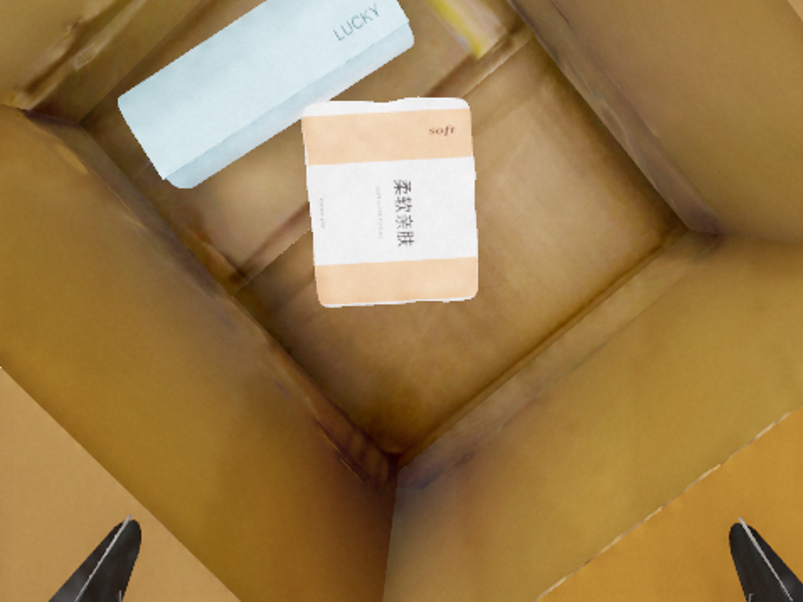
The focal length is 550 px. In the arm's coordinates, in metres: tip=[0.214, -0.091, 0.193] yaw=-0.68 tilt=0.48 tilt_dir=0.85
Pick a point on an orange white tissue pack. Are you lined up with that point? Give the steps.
Orange white tissue pack: at (394, 158)
Going straight down, the gripper lands at: (424, 299)
Error right in the image ≈ -0.015 m
Error up in the image ≈ 0.074 m
Image right, in the arm's axes = (cos(yaw), sin(yaw)) = (cos(-0.68), sin(-0.68)) = (0.778, -0.629)
Image up, in the arm's axes = (-sin(yaw), cos(yaw)) = (0.629, 0.778)
Move = error right × image right + error up × image up = -0.015 × (0.778, -0.629) + 0.074 × (0.629, 0.778) = (0.035, 0.067) m
Goal = tip + move = (0.214, -0.091) + (0.035, 0.067) = (0.249, -0.024) m
Length of the move = √(0.035² + 0.067²) = 0.076 m
Lined up (within 0.02 m)? 0.076 ≥ 0.02, so no
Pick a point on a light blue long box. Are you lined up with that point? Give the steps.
Light blue long box: at (174, 123)
Going straight down, the gripper lands at: (424, 299)
Error right in the image ≈ -0.131 m
Error up in the image ≈ 0.093 m
Image right, in the arm's axes = (cos(yaw), sin(yaw)) = (cos(-0.68), sin(-0.68)) = (0.778, -0.629)
Image up, in the arm's axes = (-sin(yaw), cos(yaw)) = (0.629, 0.778)
Move = error right × image right + error up × image up = -0.131 × (0.778, -0.629) + 0.093 × (0.629, 0.778) = (-0.043, 0.155) m
Goal = tip + move = (0.214, -0.091) + (-0.043, 0.155) = (0.171, 0.064) m
Length of the move = √((-0.043)² + 0.155²) = 0.161 m
Lined up (within 0.02 m)? 0.161 ≥ 0.02, so no
